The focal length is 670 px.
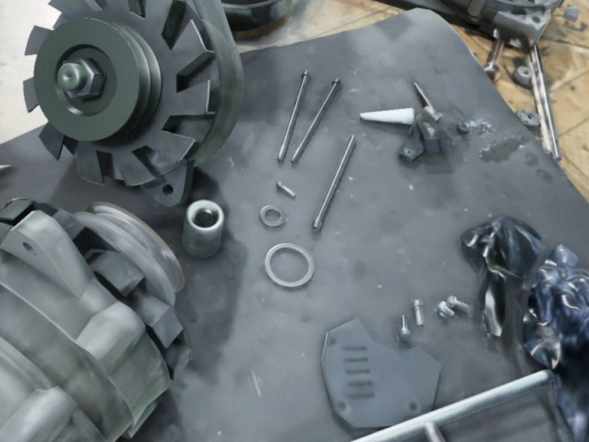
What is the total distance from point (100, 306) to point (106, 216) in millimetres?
80

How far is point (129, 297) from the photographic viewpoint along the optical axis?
34.1 cm

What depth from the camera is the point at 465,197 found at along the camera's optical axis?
55.3cm

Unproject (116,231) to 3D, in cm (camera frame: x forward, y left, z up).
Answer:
(36.5, 9.6, -0.5)

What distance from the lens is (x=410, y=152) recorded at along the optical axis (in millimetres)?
562

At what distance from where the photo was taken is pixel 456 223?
537 millimetres

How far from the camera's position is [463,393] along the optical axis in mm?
459

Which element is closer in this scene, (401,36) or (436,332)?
(436,332)

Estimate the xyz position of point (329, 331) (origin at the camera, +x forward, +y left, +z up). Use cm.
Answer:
(46.1, -2.4, -7.6)

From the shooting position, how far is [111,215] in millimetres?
381

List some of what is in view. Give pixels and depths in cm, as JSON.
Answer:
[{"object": "grey angular block", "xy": [421, 140], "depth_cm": 56.2}, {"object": "grey slotted cover", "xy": [353, 370], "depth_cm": 44.8}, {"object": "metal cooling fan", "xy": [193, 52], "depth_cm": 41.6}, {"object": "small black bag", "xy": [504, 245], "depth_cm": 51.0}]

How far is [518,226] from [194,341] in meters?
0.27

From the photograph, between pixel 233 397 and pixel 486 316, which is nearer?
pixel 233 397

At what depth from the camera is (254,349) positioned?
450 mm

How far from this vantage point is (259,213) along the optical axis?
0.51 metres

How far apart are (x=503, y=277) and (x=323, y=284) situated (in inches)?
5.04

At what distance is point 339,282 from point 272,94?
0.19 meters

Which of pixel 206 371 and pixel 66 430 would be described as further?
pixel 206 371
